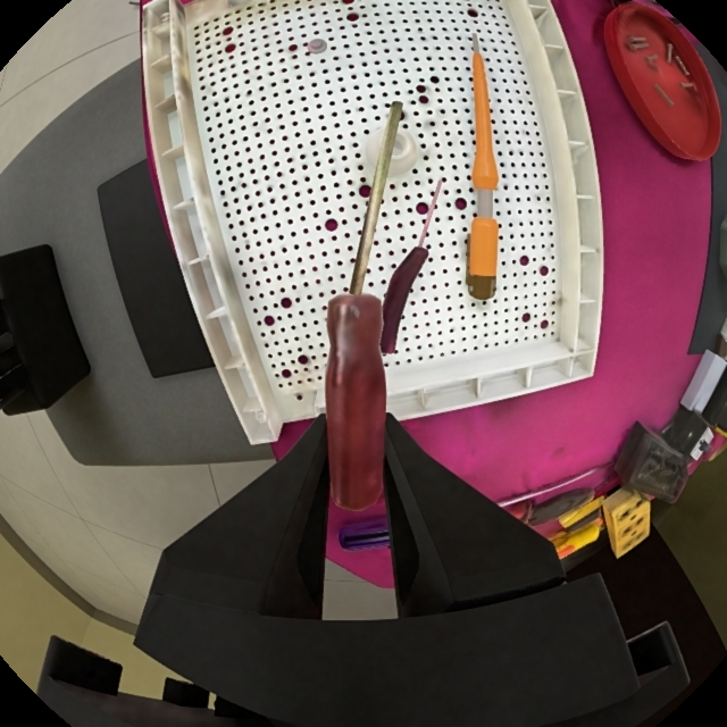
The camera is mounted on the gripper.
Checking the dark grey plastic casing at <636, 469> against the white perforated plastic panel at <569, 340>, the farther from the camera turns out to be the dark grey plastic casing.
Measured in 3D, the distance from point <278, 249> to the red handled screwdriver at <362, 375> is 7.3 centimetres.
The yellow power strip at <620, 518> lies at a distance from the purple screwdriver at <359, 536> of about 21.2 centimetres.
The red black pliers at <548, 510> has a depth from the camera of 20.1 centimetres.
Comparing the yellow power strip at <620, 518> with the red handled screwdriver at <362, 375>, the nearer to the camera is the red handled screwdriver.
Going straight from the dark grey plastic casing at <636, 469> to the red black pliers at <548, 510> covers 7.6 centimetres.
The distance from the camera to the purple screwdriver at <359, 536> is 19.2 centimetres.
